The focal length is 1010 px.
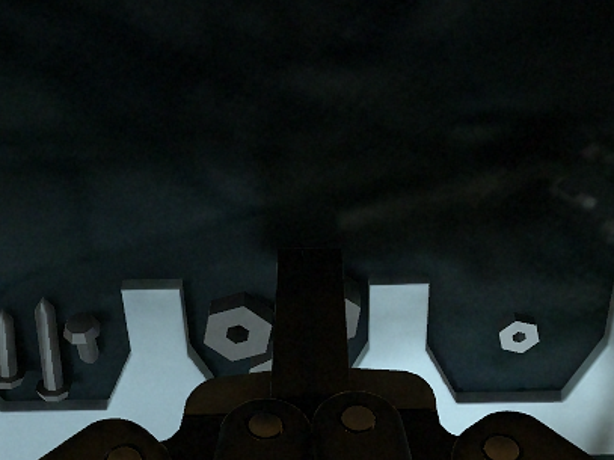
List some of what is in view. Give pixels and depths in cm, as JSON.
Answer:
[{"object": "metal nut", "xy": [240, 305], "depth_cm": 20.5}, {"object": "metal screw", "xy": [49, 386], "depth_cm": 21.7}]

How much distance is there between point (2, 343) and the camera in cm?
21.1

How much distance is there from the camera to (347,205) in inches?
7.76

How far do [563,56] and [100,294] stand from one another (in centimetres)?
10.3

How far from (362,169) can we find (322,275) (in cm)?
3.5

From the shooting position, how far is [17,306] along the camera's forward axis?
211 millimetres

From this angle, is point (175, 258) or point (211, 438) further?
point (175, 258)

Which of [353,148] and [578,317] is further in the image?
[578,317]

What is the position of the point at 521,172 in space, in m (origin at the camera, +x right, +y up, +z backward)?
(0.041, 0.011, -0.193)

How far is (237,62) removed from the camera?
180 millimetres

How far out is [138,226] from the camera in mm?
200

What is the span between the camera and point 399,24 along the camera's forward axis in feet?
0.578

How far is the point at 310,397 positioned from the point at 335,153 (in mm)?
63

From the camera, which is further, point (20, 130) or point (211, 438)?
point (20, 130)

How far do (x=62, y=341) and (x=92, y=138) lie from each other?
5.1 centimetres

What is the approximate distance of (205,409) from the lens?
14.3 cm

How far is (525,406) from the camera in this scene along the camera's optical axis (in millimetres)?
221

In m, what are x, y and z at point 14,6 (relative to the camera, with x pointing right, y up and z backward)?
(-0.050, 0.038, -0.174)
